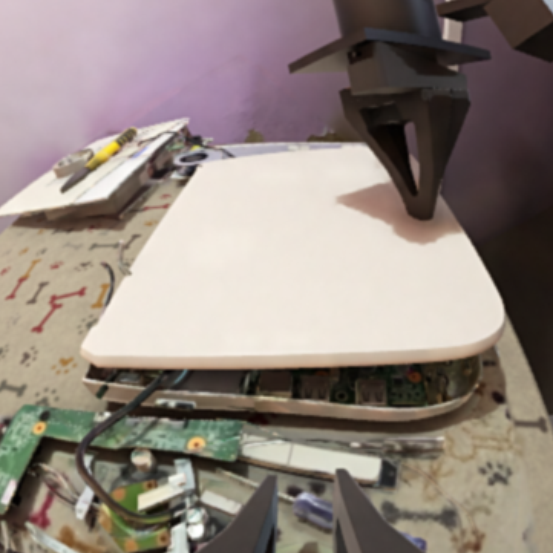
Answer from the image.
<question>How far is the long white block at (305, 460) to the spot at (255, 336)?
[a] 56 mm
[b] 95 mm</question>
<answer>a</answer>
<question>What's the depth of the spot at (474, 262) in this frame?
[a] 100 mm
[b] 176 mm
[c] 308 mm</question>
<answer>b</answer>
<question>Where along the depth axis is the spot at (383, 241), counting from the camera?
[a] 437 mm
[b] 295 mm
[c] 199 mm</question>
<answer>c</answer>
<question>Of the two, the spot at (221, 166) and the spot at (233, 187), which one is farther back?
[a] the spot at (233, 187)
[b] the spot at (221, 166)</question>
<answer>b</answer>
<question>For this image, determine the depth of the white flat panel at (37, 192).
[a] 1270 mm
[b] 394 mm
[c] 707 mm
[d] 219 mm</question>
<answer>b</answer>
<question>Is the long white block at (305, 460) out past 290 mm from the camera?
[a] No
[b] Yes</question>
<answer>a</answer>
